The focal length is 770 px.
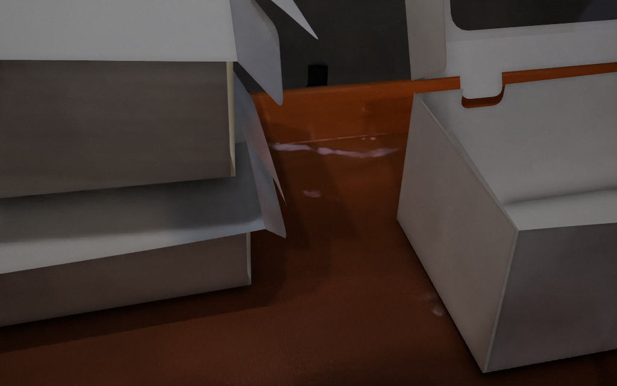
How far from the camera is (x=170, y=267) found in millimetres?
368

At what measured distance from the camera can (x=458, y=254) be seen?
356 millimetres

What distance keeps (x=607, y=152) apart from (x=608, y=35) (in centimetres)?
7.1

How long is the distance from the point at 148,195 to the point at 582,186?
26.9 centimetres

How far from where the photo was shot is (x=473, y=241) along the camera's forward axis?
0.338 m

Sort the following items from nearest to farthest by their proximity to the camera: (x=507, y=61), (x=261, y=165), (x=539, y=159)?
(x=261, y=165) < (x=507, y=61) < (x=539, y=159)

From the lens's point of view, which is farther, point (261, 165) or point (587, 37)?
point (587, 37)

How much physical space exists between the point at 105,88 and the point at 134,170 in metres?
0.039

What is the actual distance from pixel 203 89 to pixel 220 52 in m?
0.046

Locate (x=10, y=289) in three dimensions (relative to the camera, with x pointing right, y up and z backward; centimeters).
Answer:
(-13.6, -4.4, -34.8)

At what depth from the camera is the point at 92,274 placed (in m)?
0.356

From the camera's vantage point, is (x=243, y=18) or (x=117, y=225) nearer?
(x=243, y=18)

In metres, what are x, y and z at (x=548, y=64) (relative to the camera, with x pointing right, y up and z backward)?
(0.128, 0.069, -0.408)

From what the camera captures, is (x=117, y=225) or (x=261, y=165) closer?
(x=117, y=225)

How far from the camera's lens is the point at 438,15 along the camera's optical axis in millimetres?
347

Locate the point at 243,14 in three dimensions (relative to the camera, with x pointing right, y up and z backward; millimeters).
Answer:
(-23, 62, -266)

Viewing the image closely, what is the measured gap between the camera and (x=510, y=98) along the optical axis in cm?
40.6

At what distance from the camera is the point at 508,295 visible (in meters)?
0.318

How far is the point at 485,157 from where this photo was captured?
16.80 inches

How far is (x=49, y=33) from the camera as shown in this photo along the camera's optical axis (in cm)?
23.8

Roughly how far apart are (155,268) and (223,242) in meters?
0.034

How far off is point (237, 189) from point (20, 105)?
0.094 meters

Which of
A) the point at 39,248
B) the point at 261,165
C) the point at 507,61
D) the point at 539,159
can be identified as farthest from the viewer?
the point at 539,159
